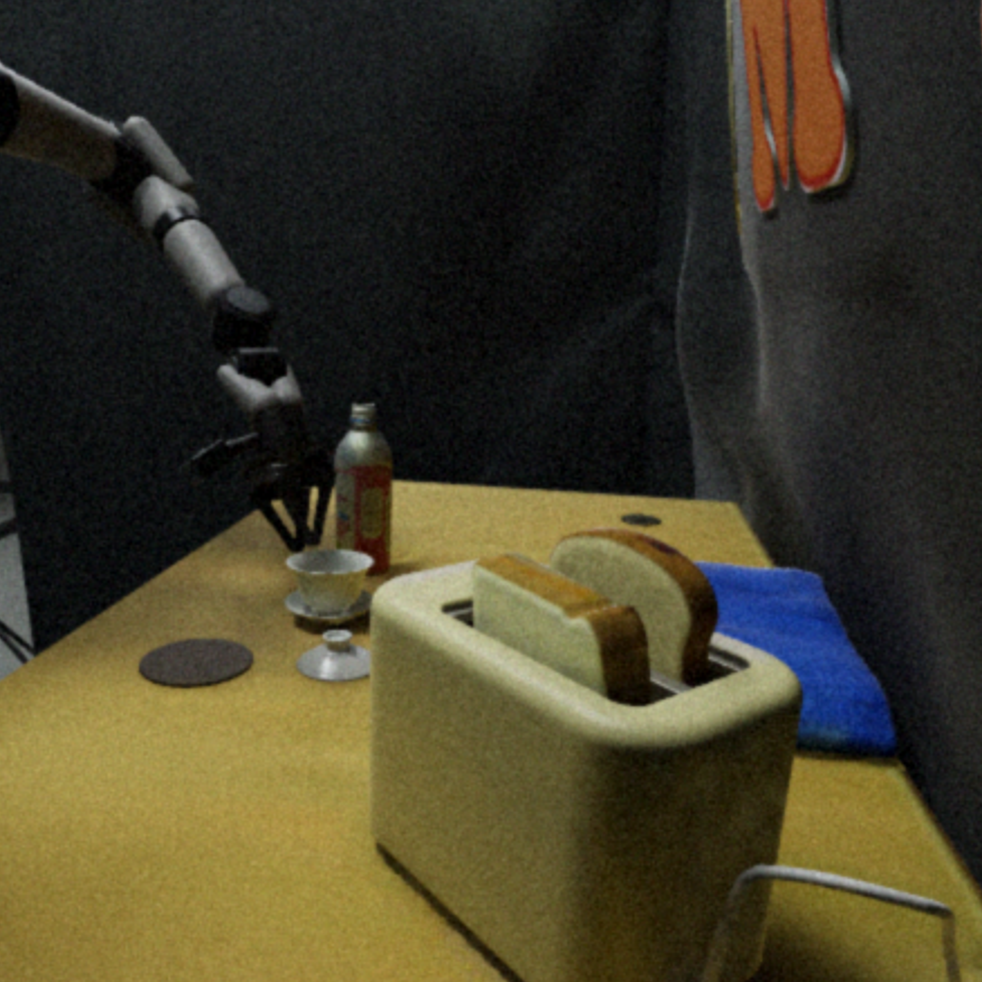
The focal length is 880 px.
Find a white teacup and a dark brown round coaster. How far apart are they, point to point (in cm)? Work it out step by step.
White teacup: at (330, 595), depth: about 86.5 cm
Dark brown round coaster: at (169, 660), depth: about 78.7 cm
Offset in the image plane: about 14.7 cm
Depth offset = 86.5 - 78.7 = 7.8 cm
Straight-line distance = sqrt(offset in the image plane^2 + depth offset^2) = sqrt(14.7^2 + 7.8^2) = 16.6 cm
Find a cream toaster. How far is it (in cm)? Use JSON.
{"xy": [570, 882], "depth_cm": 38.9}
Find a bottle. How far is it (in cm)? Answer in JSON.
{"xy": [373, 494], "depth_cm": 99.6}
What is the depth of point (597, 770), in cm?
36.7
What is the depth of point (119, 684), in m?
0.748
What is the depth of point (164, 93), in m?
1.674
